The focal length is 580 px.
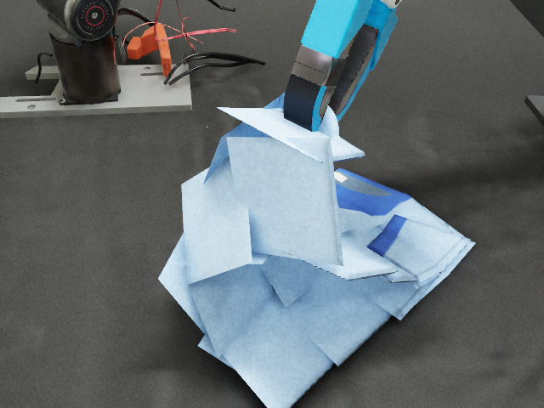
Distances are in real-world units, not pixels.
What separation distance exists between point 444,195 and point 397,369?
23.2 centimetres

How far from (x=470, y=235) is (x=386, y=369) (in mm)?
191

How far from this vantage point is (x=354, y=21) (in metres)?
0.360

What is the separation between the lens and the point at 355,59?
0.409m

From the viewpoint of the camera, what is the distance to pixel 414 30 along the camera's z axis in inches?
36.02

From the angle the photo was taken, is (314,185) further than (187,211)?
No

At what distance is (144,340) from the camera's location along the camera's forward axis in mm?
501

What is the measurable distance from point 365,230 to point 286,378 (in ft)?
0.536

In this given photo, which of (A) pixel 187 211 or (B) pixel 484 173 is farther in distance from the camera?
(B) pixel 484 173

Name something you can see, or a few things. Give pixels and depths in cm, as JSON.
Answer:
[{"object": "polo shirt", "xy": [323, 236], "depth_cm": 35.7}]

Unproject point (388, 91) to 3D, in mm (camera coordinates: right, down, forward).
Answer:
(160, -154, 789)

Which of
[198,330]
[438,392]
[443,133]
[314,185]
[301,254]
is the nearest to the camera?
[314,185]

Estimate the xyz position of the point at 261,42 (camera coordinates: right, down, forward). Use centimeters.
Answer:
(-1.6, -24.4, 87.3)

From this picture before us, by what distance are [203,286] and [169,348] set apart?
0.084 meters

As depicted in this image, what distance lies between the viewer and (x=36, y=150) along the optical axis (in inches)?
26.74

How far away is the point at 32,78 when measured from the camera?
2.573 feet

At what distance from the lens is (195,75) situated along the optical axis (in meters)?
0.805

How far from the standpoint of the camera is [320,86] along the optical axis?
0.372 metres
